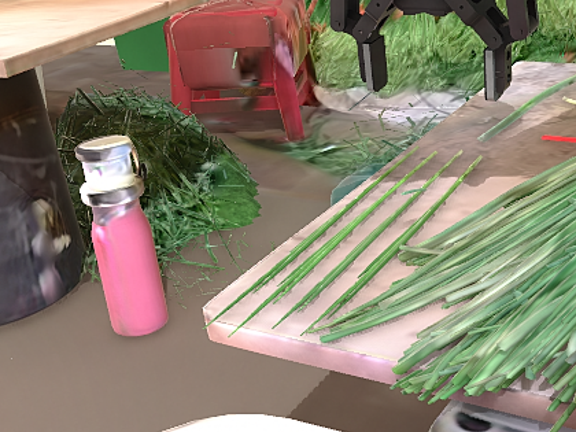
camera-to-pink bottle at (x=136, y=309) distance (centimetres): 116
farthest of the single green onion at (x=336, y=217) and pixel (x=3, y=107): pixel (x=3, y=107)
the stray green onion leaf at (x=556, y=87) depth (centimetres): 92
pixel (x=4, y=126) depth (from camera) (centimetres): 118
pixel (x=74, y=280) distance to camera (centimetres): 131
